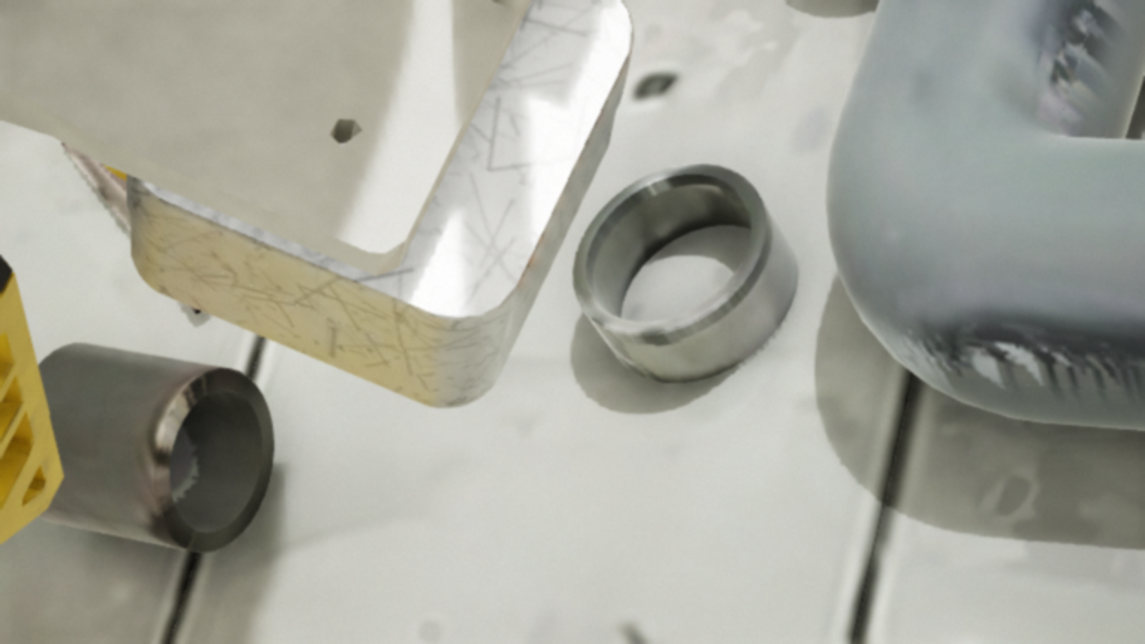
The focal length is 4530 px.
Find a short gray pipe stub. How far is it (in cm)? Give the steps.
Position in the image: (194, 430)
Edges: (133, 539), (165, 356)
Size in pixels = √((165 - 133)² + (539 - 356)²) = 186 px
Real size ≈ 2.4 cm
Distance = focal length · real size / size in pixels = 4530 · 2.4 / 186 = 58.5 cm
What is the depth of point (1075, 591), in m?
0.54
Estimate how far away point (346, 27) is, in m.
0.45
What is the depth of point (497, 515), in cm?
58.5
